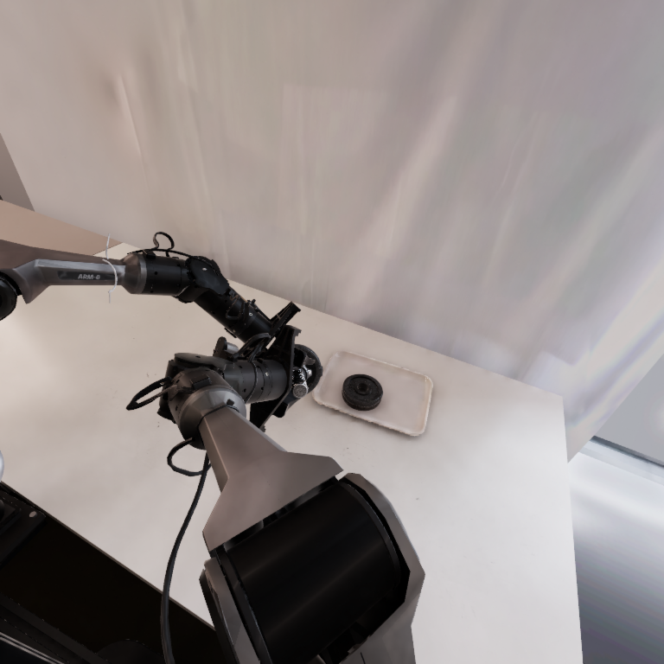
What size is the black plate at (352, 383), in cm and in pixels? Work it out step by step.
True size: about 9.3 cm
Edge pixels: (342, 390), (383, 390)
Apparent size = 383 - 342 = 41 px
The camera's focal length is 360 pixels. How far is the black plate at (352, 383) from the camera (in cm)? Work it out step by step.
Distance from the camera = focal length * true size / apparent size = 360 * 9.3 / 41 = 81.7 cm
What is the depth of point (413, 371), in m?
0.902
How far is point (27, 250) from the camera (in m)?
0.404
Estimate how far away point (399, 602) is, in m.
0.188
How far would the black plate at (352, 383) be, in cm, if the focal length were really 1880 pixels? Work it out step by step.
Distance from the camera = focal length * true size / apparent size = 1880 * 9.3 / 41 = 426.4 cm
